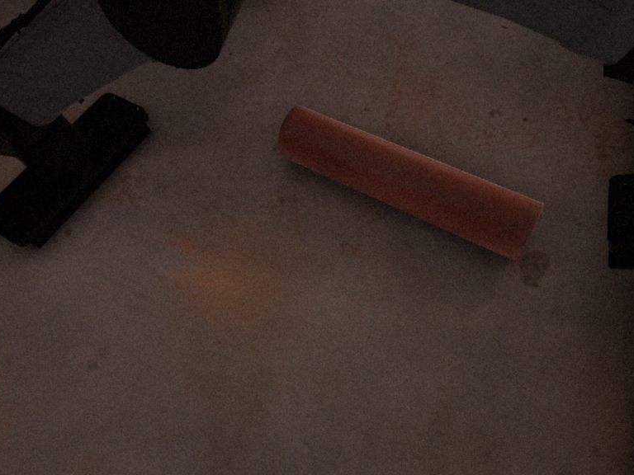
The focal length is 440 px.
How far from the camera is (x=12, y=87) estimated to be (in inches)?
13.59

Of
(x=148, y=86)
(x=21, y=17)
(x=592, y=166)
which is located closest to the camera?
(x=21, y=17)

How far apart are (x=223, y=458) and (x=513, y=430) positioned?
0.238 m

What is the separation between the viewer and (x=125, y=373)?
1.345 feet

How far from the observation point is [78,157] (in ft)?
1.559

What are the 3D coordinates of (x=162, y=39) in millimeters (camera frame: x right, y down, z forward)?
(-80, -103, 232)

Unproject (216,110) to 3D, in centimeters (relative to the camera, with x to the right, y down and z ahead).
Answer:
(-12.2, -15.5, 54.5)

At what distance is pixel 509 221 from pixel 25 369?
1.519ft

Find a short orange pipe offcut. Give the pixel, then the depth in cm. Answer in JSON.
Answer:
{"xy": [471, 209], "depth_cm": 38.5}

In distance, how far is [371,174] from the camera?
0.419 meters

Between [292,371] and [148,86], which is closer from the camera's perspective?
[292,371]

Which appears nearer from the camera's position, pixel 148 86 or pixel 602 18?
pixel 602 18

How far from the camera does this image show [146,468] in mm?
371

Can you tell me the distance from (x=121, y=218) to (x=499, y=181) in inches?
15.99

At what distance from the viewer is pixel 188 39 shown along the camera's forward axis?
228 mm

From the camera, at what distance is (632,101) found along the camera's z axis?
1.573ft

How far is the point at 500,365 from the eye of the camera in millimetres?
373

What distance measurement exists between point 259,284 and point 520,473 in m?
0.272
